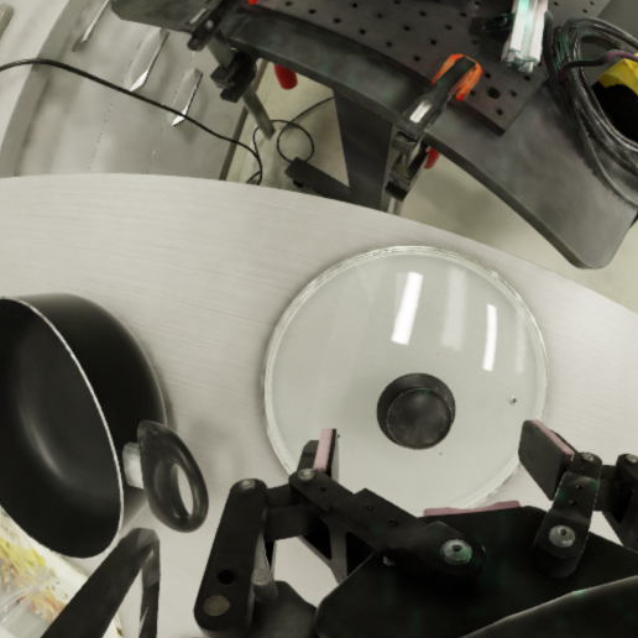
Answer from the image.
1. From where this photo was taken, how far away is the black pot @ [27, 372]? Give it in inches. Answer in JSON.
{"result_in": 12.7}
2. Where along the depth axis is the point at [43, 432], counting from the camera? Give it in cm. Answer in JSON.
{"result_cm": 33.0}
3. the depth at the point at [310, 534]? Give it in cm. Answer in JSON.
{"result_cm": 10.1}
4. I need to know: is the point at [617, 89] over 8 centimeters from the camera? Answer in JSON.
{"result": true}
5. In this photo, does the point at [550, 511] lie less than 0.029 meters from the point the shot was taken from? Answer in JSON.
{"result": false}
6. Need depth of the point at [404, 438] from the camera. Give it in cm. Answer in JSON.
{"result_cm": 22.9}
